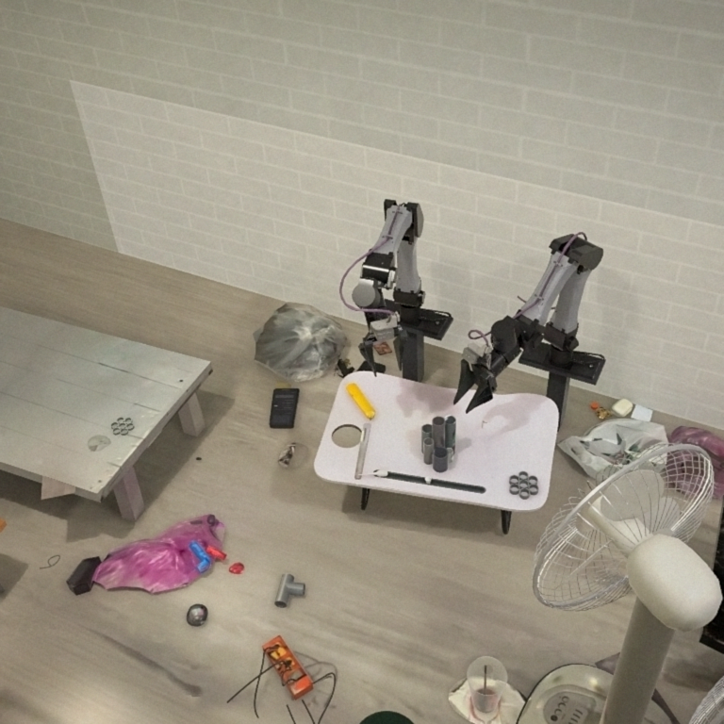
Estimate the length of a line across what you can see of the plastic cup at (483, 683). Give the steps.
True size ≈ 8.6 cm
Opposite edges: (466, 676), (502, 692)
Size in the image = √((502 - 466)² + (692 - 676)²) = 39 px
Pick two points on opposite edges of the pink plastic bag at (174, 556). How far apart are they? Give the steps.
True size ≈ 33.7 cm
Opposite edges: (103, 585), (223, 537)
Size in the image = √((223 - 103)² + (585 - 537)²) = 129 px
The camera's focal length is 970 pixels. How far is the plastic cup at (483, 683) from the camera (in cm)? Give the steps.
Depth = focal length × true size / size in the image = 970 × 8.6 / 39 = 213.9 cm
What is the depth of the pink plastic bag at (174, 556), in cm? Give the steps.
Depth = focal length × true size / size in the image = 970 × 33.7 / 129 = 253.4 cm
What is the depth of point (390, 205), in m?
2.513
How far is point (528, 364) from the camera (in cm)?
273.8
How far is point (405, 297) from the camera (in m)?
2.762
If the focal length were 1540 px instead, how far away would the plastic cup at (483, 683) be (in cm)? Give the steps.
Depth = focal length × true size / size in the image = 1540 × 8.6 / 39 = 339.6 cm
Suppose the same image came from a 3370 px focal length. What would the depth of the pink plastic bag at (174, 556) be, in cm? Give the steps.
Depth = focal length × true size / size in the image = 3370 × 33.7 / 129 = 880.4 cm
